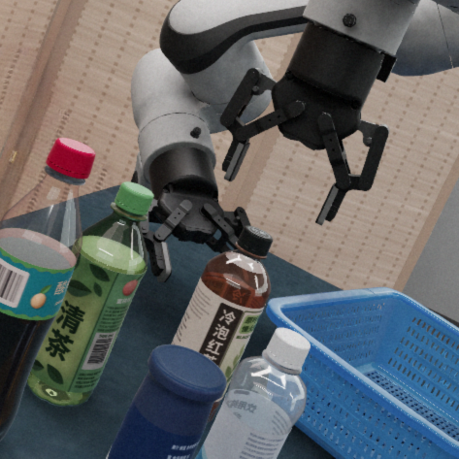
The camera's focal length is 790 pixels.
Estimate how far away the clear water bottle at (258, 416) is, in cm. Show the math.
Physical size: about 5.5 cm
Opposite edges: (223, 401), (290, 430)
Size in pixels = sqrt((290 - 223)^2 + (430 - 401)^2) = 73 px
Depth = focal length * physical size / size in pixels = 790 * 5.5 / 73 = 59.5 cm
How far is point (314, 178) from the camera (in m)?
1.838
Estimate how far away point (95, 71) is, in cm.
175.7
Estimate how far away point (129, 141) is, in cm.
178.1
